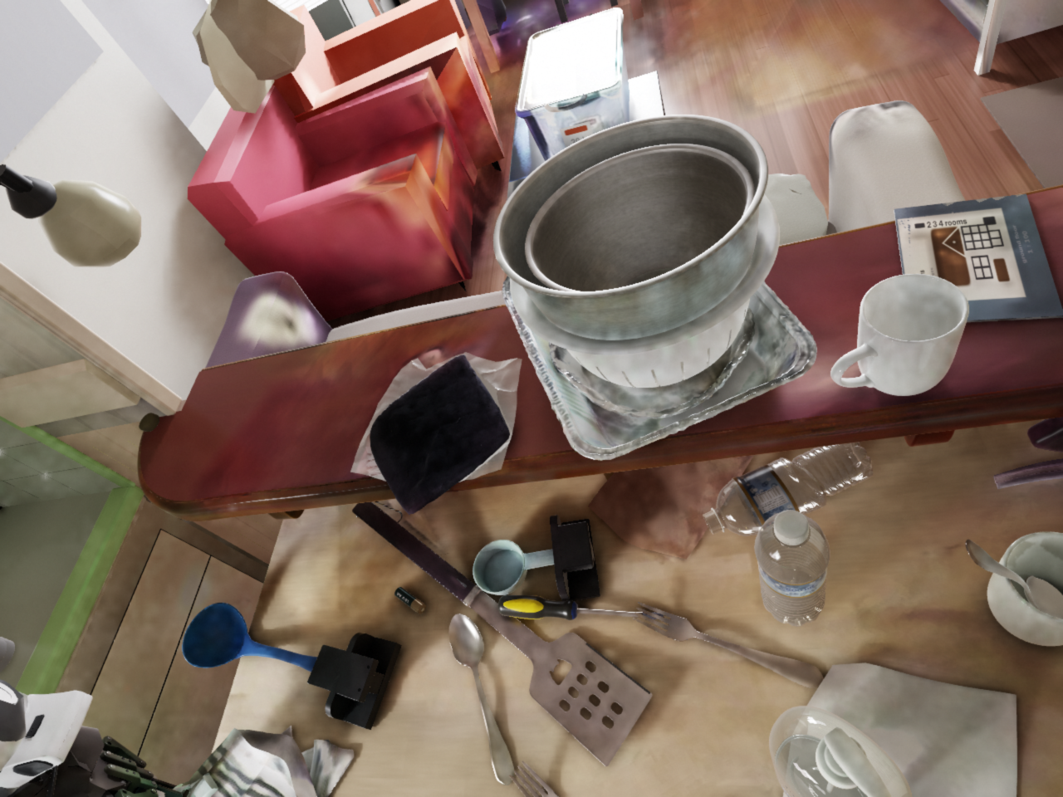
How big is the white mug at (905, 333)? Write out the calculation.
True span ≈ 11.3 cm
Opposite edges: (880, 390), (931, 275)
Apparent span = √((931 - 880)² + (390 - 275)²) = 126 px
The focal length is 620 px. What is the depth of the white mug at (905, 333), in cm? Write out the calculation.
Distance from the camera = focal length × true span / apparent span = 620 × 11.3 / 126 = 55.6 cm
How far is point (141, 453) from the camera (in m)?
0.961
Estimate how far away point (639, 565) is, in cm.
76.5
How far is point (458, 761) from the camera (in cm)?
70.4
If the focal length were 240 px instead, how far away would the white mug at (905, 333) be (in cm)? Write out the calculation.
Distance from the camera = focal length × true span / apparent span = 240 × 11.3 / 126 = 21.5 cm
